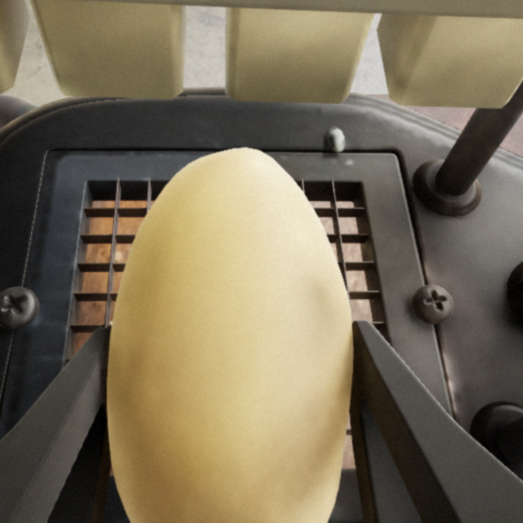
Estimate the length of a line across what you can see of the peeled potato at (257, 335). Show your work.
Physical size ≈ 4.6 cm
Endpoints: (110, 335), (352, 335)
Size in the image = 352 - 110 = 242 px
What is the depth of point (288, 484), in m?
0.092
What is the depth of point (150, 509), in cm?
9.5
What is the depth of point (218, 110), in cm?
20.5
